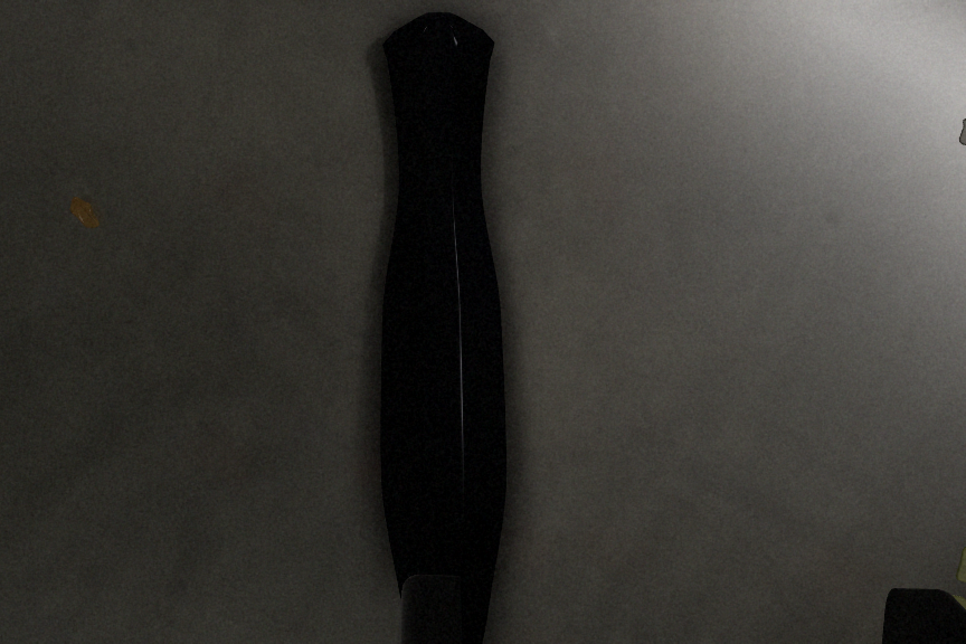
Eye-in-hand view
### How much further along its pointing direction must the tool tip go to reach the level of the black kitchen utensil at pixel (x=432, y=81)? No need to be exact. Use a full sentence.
The fingertips would draw even with the black kitchen utensil after a forward move of 0.10 meters.

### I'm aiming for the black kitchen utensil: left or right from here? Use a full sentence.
Aligning the TCP with the black kitchen utensil requires a shift to the left.

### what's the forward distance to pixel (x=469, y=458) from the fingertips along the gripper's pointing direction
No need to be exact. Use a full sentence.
The along-axis distance from the fingertips to pixel (x=469, y=458) works out to 0.10 meters.

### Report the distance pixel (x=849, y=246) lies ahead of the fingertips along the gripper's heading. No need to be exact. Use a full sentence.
In the pointing direction, the distance still to close between the jaws and pixel (x=849, y=246) is 0.11 meters.

